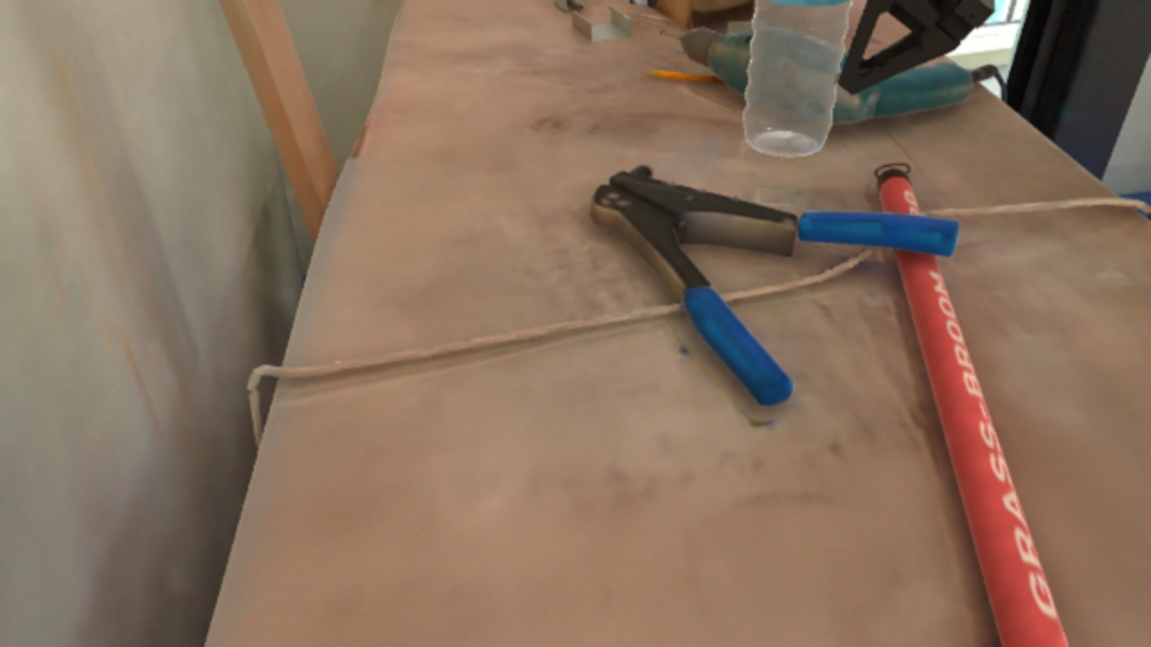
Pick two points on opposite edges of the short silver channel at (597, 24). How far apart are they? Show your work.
Actual size ≈ 6.8 cm
Edges: (574, 28), (630, 20)
Apparent size = √((630 − 574)² + (28 − 20)²) = 57 px
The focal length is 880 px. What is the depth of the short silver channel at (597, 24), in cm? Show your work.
Depth = focal length × actual size ÷ apparent size = 880 × 6.8 ÷ 57 = 105.0 cm
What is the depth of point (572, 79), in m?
0.90
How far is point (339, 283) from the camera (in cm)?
58.8
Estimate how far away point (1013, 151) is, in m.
0.75
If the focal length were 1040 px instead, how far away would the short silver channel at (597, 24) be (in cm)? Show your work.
Depth = focal length × actual size ÷ apparent size = 1040 × 6.8 ÷ 57 = 124.1 cm
